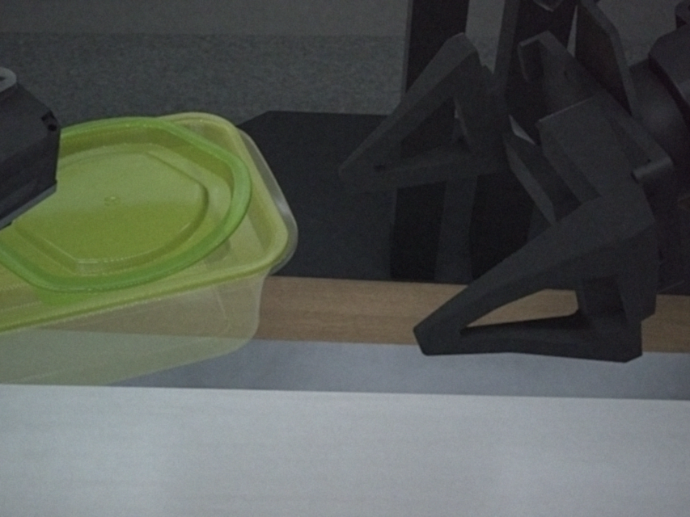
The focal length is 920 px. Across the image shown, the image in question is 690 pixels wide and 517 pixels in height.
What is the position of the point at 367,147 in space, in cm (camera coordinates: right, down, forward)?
(1.0, -4.8, 39.4)

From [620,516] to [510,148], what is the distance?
0.936 feet

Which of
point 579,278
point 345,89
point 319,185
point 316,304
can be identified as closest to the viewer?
point 579,278

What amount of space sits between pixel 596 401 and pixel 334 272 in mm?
887

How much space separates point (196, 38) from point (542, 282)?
69.31 inches

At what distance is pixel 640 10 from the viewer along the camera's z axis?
2111 mm

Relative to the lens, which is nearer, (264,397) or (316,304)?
(264,397)

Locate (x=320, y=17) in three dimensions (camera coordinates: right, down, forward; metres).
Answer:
(-0.055, -0.542, 2.053)

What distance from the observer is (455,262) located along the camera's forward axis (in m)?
1.059

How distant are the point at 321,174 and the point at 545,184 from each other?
0.810 metres

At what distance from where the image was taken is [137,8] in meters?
2.065

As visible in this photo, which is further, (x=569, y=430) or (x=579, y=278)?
(x=579, y=278)

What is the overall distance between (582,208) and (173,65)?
65.60 inches

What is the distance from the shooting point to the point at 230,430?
0.490ft

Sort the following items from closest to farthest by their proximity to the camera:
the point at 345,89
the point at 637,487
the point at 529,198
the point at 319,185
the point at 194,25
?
1. the point at 637,487
2. the point at 529,198
3. the point at 319,185
4. the point at 345,89
5. the point at 194,25

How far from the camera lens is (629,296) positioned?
1.014ft

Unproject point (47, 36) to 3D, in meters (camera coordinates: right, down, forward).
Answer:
(-0.638, -0.476, 1.946)

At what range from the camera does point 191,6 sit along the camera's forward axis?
2.076 metres

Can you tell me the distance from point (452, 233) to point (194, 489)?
3.193 ft

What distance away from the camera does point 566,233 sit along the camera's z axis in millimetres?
303

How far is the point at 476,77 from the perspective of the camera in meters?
0.390

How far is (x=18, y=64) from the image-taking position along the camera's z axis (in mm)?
1859

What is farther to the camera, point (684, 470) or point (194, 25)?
point (194, 25)
